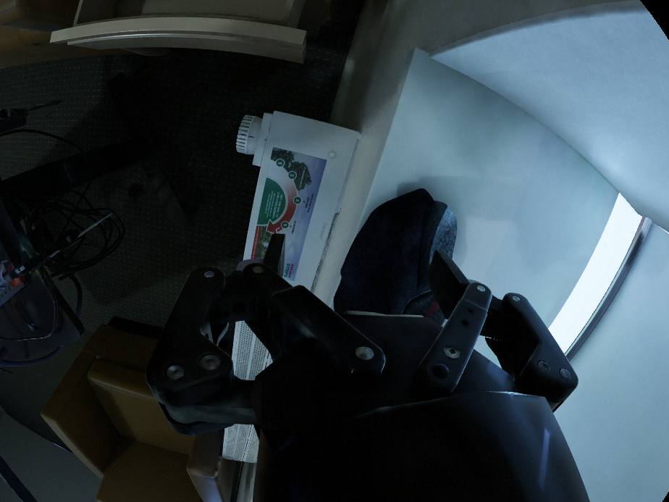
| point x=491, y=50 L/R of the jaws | right |
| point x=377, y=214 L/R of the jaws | right |
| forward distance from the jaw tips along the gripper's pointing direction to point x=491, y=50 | 0.018 m |
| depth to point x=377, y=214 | 0.231 m |
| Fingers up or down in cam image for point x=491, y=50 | up |
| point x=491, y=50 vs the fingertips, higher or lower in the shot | higher |
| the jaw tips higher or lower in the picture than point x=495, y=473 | higher |
